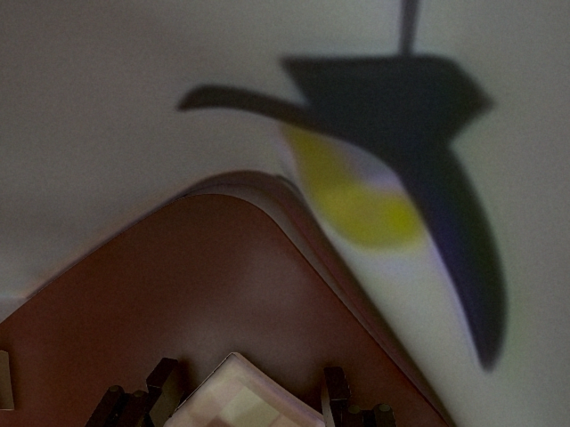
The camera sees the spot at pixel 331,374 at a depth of 8.3 cm.
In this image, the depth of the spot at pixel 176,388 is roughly 8.1 cm.
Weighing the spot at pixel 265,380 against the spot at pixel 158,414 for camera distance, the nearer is the spot at pixel 158,414.
